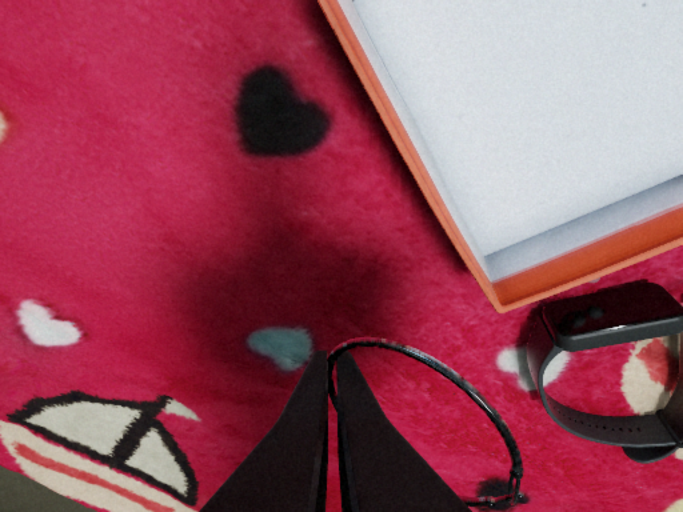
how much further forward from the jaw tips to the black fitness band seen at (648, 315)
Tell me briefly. Close to 3.6cm.
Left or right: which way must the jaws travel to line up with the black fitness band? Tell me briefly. Pretty sure it's right.
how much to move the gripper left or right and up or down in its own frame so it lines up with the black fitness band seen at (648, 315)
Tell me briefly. Shift 11.5cm to the right and 1.3cm down.
